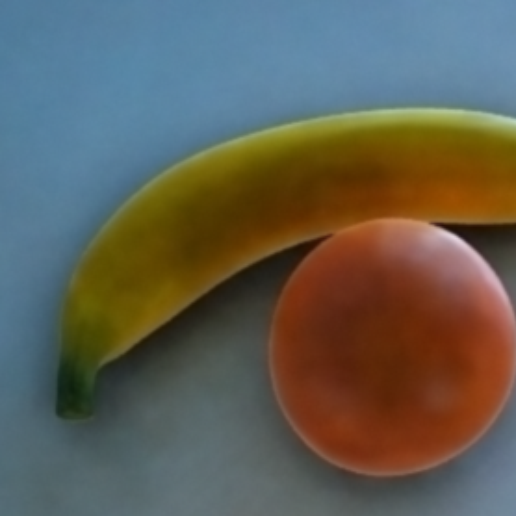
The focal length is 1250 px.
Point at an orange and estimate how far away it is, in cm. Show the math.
Position in the image: (424, 323)
Endpoints: (393, 219), (393, 475)
Size in pixels = 475 − 219 = 256 px
True size ≈ 7.0 cm
Depth = focal length × true size ÷ size in pixels = 1250 × 7.0 ÷ 256 = 34.2 cm
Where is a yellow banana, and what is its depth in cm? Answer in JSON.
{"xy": [277, 175], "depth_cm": 37.3}
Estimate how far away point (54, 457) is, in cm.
38.8
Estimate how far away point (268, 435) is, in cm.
38.9
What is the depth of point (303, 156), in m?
0.373
